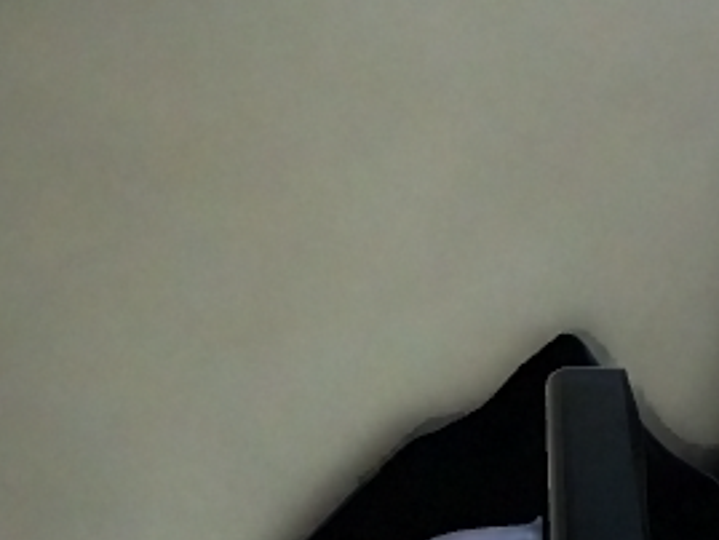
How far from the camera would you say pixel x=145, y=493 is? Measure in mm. 319 mm
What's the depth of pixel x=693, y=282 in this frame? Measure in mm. 361 mm
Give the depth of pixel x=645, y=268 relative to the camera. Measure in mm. 355 mm
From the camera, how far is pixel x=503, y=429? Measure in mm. 344 mm
